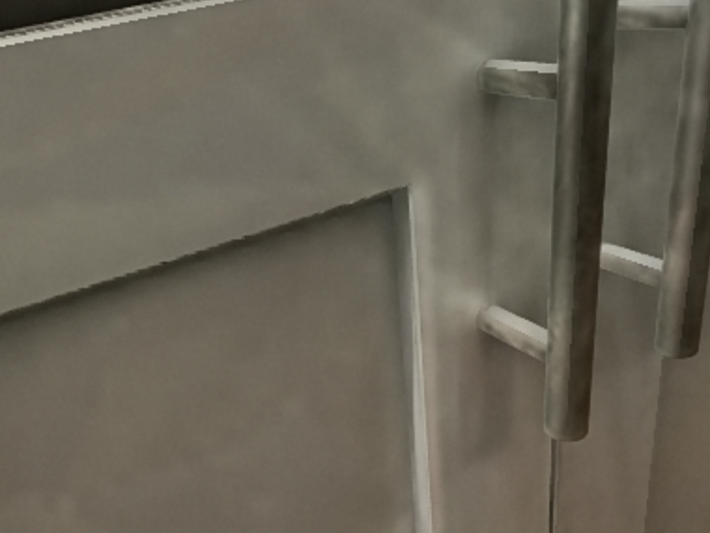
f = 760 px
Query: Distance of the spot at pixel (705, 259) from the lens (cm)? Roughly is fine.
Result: 24
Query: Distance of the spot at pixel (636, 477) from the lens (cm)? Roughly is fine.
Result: 34
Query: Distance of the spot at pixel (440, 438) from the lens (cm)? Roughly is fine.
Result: 25
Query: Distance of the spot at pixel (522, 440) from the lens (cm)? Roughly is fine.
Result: 28
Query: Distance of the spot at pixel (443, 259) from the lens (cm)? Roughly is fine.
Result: 23
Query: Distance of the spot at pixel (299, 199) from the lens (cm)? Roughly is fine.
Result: 20
